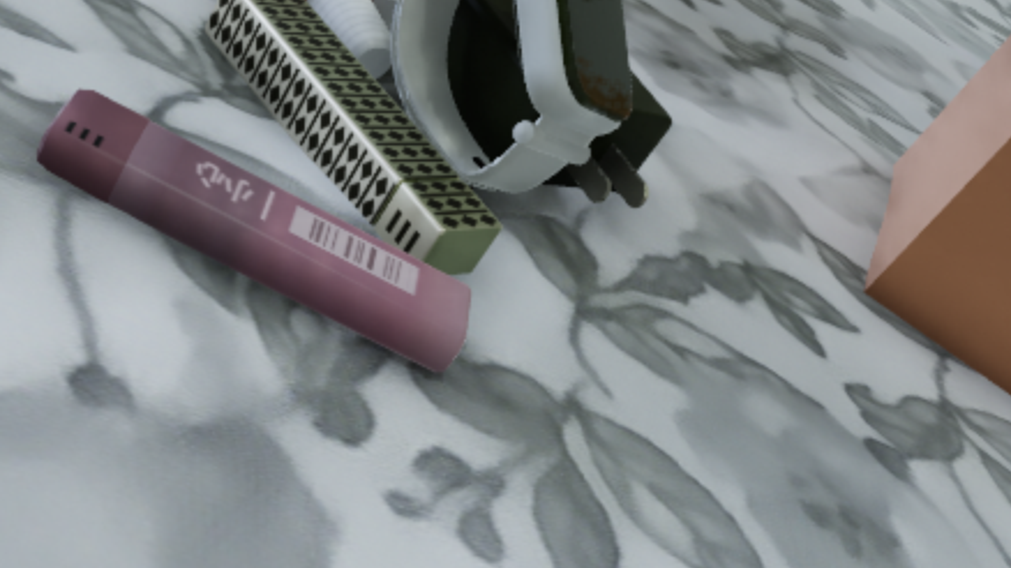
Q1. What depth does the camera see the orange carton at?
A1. The depth of the orange carton is 34 centimetres.

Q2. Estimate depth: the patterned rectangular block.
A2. The range from the camera to the patterned rectangular block is 25 centimetres.

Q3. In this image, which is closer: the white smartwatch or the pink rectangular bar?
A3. For the white smartwatch versus the pink rectangular bar, closer to the camera is the pink rectangular bar.

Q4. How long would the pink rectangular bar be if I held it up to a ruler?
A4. Tip to tip, the pink rectangular bar measures about 8 centimetres.

